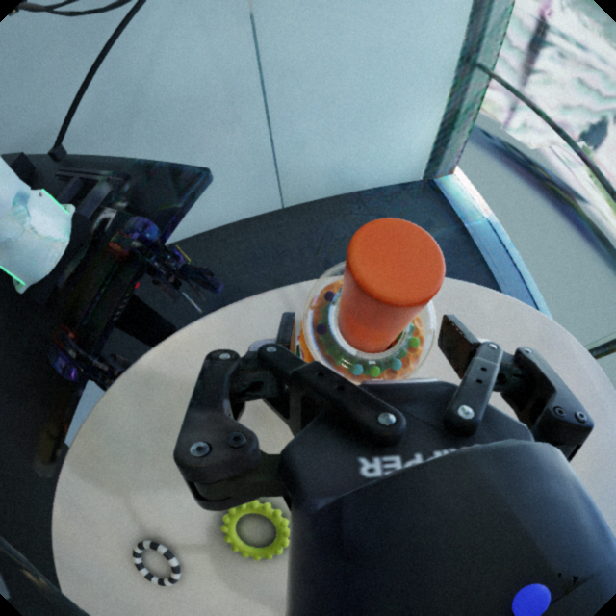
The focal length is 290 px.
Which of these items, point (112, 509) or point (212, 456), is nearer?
point (212, 456)

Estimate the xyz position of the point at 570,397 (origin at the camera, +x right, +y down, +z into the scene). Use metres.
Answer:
(0.101, 0.034, 0.075)

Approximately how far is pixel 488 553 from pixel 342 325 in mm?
139

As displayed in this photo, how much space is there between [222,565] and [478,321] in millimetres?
388

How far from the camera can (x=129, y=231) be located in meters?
0.396

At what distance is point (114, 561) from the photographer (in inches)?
7.64

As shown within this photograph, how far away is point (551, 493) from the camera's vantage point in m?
0.027

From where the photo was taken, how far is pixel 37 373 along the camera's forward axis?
33.1cm

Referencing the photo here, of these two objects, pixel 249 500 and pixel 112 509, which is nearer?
pixel 249 500

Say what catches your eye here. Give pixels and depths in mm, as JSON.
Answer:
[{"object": "green ring", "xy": [281, 533], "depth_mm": 212}]

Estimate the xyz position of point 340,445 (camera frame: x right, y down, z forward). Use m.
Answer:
(0.009, 0.038, 0.073)

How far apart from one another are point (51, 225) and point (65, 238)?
0.036 m

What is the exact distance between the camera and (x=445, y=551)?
0.085 feet

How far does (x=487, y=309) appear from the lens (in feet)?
0.979

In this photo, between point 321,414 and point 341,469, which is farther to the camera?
point 321,414

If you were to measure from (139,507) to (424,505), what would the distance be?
0.339m

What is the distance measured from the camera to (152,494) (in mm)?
234

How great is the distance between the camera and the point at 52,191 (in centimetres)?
51.6
